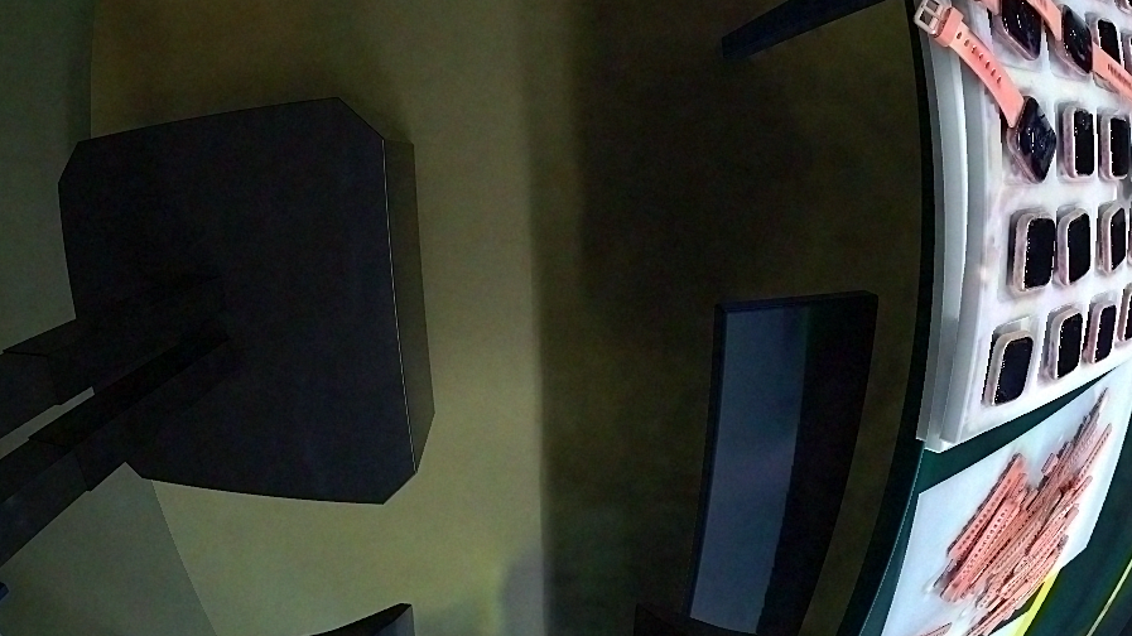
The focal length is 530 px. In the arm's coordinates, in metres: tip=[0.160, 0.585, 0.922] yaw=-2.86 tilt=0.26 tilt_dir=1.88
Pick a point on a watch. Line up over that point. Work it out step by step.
Watch: at (945, 27)
Spot straight below the gripper: (514, 221)
Error right in the image ≈ 0.206 m
Error up in the image ≈ 0.177 m
Image right, in the arm's axes = (cos(yaw), sin(yaw)) = (cos(-2.86), sin(-2.86)) = (-0.961, -0.278)
Image up, in the arm's axes = (-sin(yaw), cos(yaw)) = (0.278, -0.961)
Move = error right × image right + error up × image up = 0.206 × (-0.961, -0.278) + 0.177 × (0.278, -0.961) = (-0.149, -0.227) m
Target = tip + move = (0.160, 0.585) + (-0.149, -0.227) = (0.011, 0.358) m
Distance to move = √((-0.149)² + (-0.227)²) = 0.272 m
Lined up before moving (within 0.02 m)? 0.272 ≥ 0.02, so no
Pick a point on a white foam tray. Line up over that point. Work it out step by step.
White foam tray: at (953, 259)
Spot straight below the gripper: (514, 221)
Error right in the image ≈ 0.239 m
Error up in the image ≈ 0.059 m, ignoring height (the point only appears below the landing spot because of the viewpoint)
Image right, in the arm's axes = (cos(yaw), sin(yaw)) = (cos(-2.86), sin(-2.86)) = (-0.961, -0.278)
Image up, in the arm's axes = (-sin(yaw), cos(yaw)) = (0.278, -0.961)
Move = error right × image right + error up × image up = 0.239 × (-0.961, -0.278) + 0.059 × (0.278, -0.961) = (-0.213, -0.123) m
Target = tip + move = (0.160, 0.585) + (-0.213, -0.123) = (-0.053, 0.462) m
Distance to move = √((-0.213)² + (-0.123)²) = 0.246 m
Lined up before moving (within 0.02 m)? 0.246 ≥ 0.02, so no
